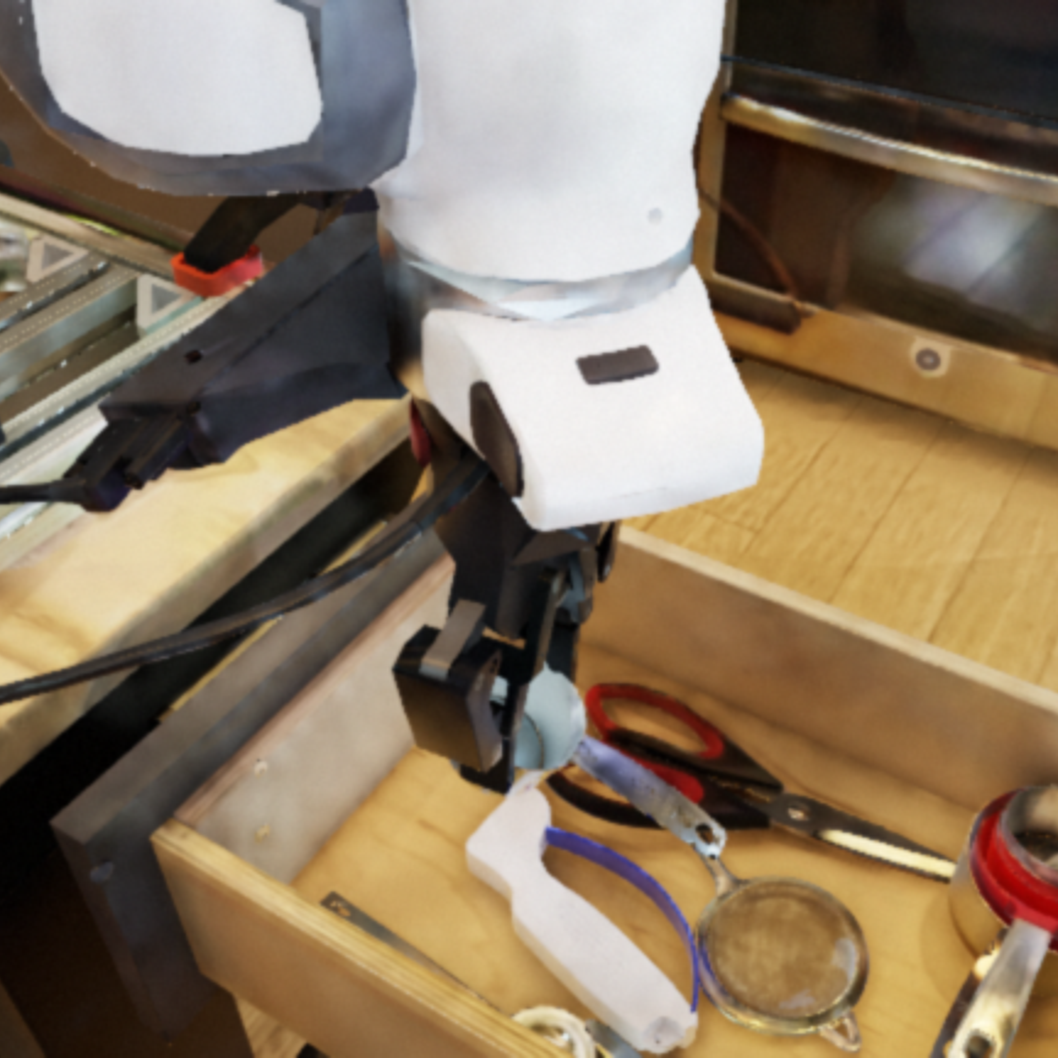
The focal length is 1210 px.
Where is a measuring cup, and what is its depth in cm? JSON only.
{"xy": [1039, 836], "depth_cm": 56.1}
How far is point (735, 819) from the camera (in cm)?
58.0
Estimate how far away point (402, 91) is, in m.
0.275
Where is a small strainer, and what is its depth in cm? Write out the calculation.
Location: (814, 956)
Endpoints: (760, 1033), (791, 876)
Apparent span = √((791 - 760)² + (1033 - 876)²) = 160 px
Real span ≈ 7.2 cm
Depth = focal length × real span / apparent span = 1210 × 7.2 / 160 = 54.5 cm
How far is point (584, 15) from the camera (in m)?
0.262
